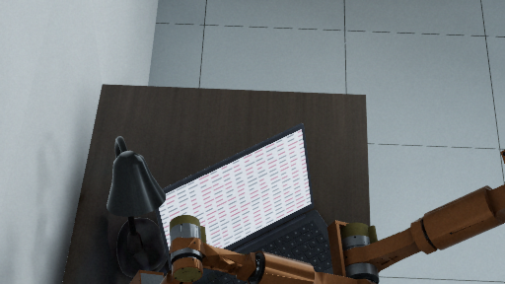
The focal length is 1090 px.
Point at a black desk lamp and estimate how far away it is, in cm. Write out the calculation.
Location: (146, 191)
Edges: (106, 207), (159, 206)
Apparent size = sqrt((159 - 106)**2 + (207 - 206)**2) = 53 px
Physical size ~ 8.5 cm
Distance from the camera = focal length * physical size / apparent size = 1090 * 8.5 / 53 = 174.8 cm
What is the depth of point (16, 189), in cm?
164.4
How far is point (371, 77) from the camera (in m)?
3.360
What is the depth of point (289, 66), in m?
3.380
